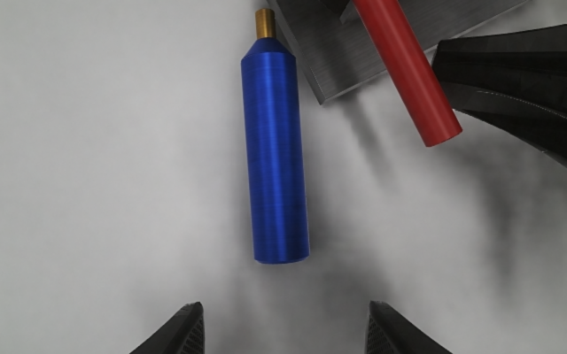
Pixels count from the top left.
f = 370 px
The depth of the blue cylinder near (282, 134) is 17.3 cm.
From the viewpoint of this photo, the point at (197, 343) is 10.3 cm away.
The point at (17, 190) appears at a camera distance of 18.5 cm.
The point at (18, 100) is at a depth of 18.7 cm.
For the point at (461, 26) versus the point at (279, 149), closer to the camera is the point at (279, 149).
The point at (267, 285) has a depth from the camera of 19.7 cm.
From the lens, the point at (81, 7) is about 19.2 cm away.
